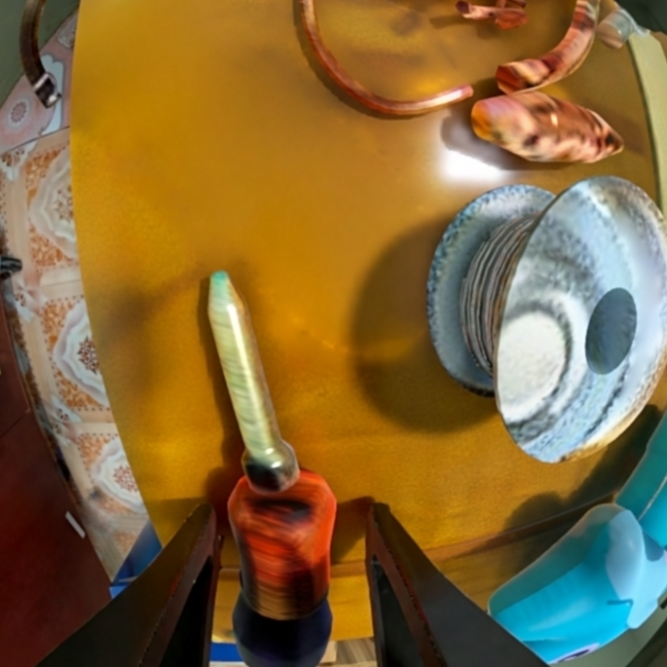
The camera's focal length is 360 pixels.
**Please estimate how far the screwdriver at pixel (283, 494) lies from point (531, 203). Measure in inches. Just the number.**
3

**camera to the blue toy dolphin at pixel (606, 564) distance pls
Measure in inches. Just the number.**
3

**Does point (475, 318) lie beyond 5.6 inches of the camera? Write 1 for yes and 0 for no.**
0

**Camera distance of the screwdriver at pixel (283, 494) in inches? Just the number.**
3

**Would you say point (531, 203) sits under 1.6 inches away from the camera? Write 1 for yes and 0 for no.**
0

**does the solder wire spool at pixel (580, 344) exceed 4 inches in distance from the camera
Write 1 for yes and 0 for no.**
0

**Along the viewing direction, how far away is point (192, 598) in inches? Just the number.**
3

**How far apart are point (262, 524) and the blue toy dolphin at pixel (606, 564) in real space, point to point in inches? Just the number.**
4

